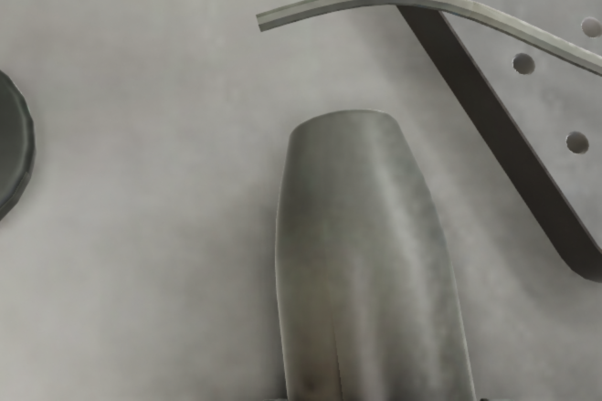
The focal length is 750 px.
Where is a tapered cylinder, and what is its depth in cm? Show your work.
Pixel: (370, 335)
Endpoints: (274, 269), (448, 251)
Span in the image = √((448 - 274)² + (269 - 251)²) = 175 px
True span ≈ 3.6 cm
Depth = focal length × true span / span in the image = 750 × 3.6 / 175 = 15.4 cm
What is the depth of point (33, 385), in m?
0.175
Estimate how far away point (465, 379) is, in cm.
14.9
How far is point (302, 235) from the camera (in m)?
0.156
